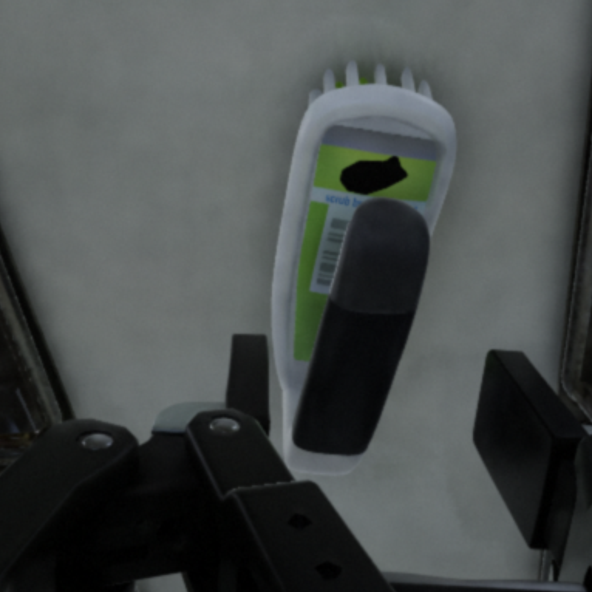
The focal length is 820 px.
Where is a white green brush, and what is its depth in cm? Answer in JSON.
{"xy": [379, 220], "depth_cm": 16.9}
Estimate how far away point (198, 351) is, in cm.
27.7
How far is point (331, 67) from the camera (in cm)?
21.5
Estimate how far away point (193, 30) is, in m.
0.211
